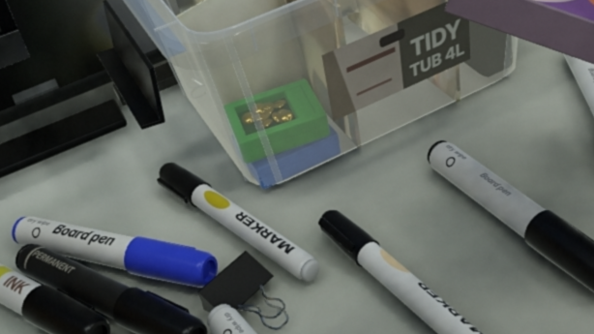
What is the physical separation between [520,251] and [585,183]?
0.06 meters

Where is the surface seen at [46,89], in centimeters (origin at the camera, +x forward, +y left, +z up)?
(57.5, 16.8, 5.2)

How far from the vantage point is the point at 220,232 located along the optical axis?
19.22 inches

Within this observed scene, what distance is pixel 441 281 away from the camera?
1.407ft

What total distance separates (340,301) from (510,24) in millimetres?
163

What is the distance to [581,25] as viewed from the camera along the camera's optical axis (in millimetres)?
357

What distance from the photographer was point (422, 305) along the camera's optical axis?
0.40 metres

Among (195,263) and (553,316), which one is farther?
(195,263)

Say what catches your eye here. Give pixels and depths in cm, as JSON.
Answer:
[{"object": "white marker", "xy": [109, 246], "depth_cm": 46.8}, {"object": "clear plastic box", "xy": [303, 79], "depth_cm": 46.2}]

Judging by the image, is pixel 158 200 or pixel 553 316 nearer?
pixel 553 316

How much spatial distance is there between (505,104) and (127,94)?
23.2 cm

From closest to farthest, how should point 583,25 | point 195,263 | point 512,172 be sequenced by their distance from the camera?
point 583,25
point 195,263
point 512,172

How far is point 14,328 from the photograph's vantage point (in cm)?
46.3

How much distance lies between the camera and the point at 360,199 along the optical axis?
0.49 m

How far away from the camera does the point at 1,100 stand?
22.54 inches

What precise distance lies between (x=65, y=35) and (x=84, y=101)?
52 millimetres

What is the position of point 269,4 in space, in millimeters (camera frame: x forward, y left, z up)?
(519, 17, 100)

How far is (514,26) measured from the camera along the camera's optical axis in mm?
367
